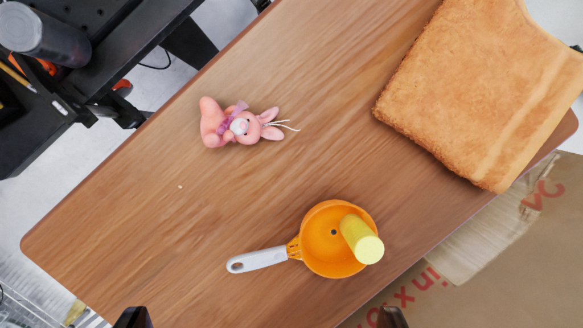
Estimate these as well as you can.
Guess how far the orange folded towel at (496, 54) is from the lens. 10.1 in from the camera.
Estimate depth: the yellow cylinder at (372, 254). That's 9.2 in.
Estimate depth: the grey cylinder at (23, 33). Depth: 8.7 in.
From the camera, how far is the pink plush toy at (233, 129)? 9.4 in.
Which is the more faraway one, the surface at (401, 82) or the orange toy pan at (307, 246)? It's the orange toy pan at (307, 246).
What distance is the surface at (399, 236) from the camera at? 12.0 in.
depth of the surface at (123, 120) I'd say 13.9 in.
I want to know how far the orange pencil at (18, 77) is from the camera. Looks like 11.3 in.
